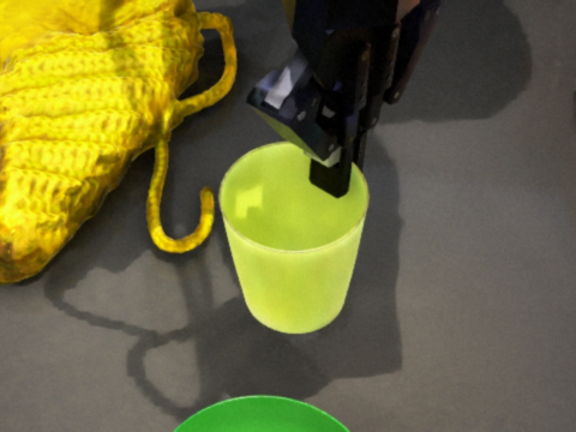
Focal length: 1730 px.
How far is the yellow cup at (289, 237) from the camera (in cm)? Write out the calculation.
True size ~ 7.3 cm
Endpoints: (224, 222), (357, 253)
Size in pixels = sqrt((357 - 224)**2 + (253 - 222)**2) = 137 px
Depth = focal length * true size / size in pixels = 1730 * 7.3 / 137 = 92.2 cm
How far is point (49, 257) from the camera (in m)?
1.046
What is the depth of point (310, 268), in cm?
87.7
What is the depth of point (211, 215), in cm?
106.2
